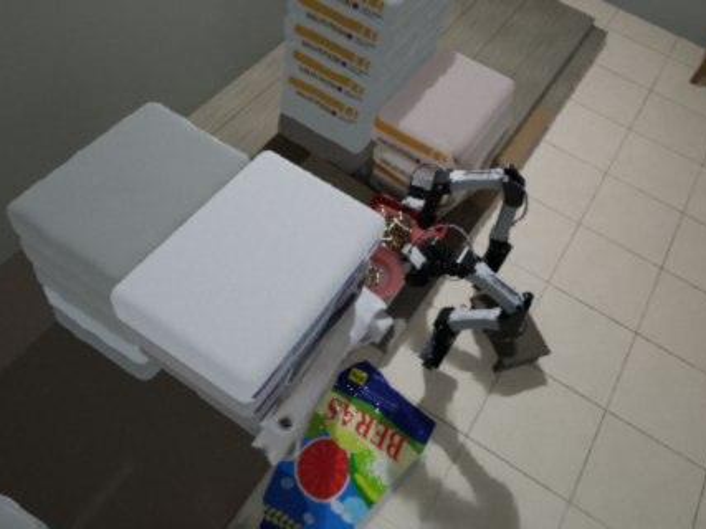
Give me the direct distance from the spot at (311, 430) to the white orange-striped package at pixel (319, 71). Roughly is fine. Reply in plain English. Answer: The spot at (311, 430) and the white orange-striped package at pixel (319, 71) are 1.3 metres apart.
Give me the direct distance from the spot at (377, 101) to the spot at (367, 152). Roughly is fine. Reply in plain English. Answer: The spot at (377, 101) and the spot at (367, 152) are 0.3 metres apart.
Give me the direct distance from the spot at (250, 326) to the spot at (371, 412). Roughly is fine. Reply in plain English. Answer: The spot at (250, 326) and the spot at (371, 412) are 0.9 metres apart.
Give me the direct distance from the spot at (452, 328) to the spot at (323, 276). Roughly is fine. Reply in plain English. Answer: The spot at (452, 328) and the spot at (323, 276) are 0.7 metres apart.
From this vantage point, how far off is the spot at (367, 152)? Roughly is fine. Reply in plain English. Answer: The scene depth at the spot at (367, 152) is 2.7 metres.
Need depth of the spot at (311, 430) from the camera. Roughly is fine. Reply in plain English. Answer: The camera's distance to the spot at (311, 430) comes out to 2.1 metres.
